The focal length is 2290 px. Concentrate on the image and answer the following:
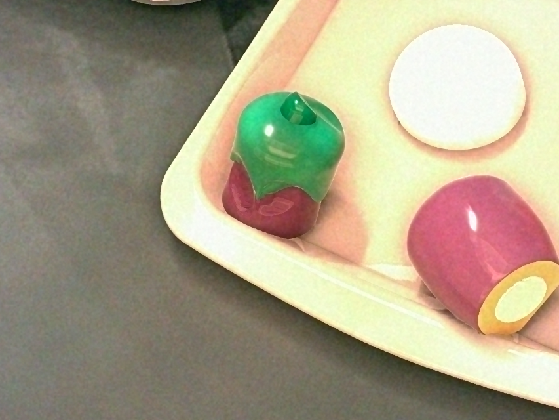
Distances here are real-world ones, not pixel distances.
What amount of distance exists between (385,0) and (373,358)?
0.399 feet

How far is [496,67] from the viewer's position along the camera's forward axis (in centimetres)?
64.1

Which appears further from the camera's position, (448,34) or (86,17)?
(86,17)

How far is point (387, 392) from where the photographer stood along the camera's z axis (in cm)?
60.9

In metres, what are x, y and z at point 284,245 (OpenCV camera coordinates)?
(0.001, 0.010, 0.623)

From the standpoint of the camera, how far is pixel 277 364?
0.616 m

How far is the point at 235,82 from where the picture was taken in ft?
2.150

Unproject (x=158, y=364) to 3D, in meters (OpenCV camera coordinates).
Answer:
(-0.033, 0.042, 0.618)

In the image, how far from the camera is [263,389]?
0.612 m

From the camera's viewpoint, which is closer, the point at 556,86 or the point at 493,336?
the point at 493,336

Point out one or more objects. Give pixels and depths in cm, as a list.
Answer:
- white toy egg [455,69]: 63.8 cm
- eggplant [280,180]: 61.4 cm

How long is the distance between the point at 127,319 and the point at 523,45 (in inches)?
5.62

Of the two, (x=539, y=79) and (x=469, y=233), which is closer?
(x=469, y=233)

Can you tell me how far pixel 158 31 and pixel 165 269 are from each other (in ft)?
0.280

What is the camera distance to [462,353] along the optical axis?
60.0 centimetres

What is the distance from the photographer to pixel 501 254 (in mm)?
591

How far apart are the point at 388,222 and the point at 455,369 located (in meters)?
0.056

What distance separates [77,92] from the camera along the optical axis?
673 mm
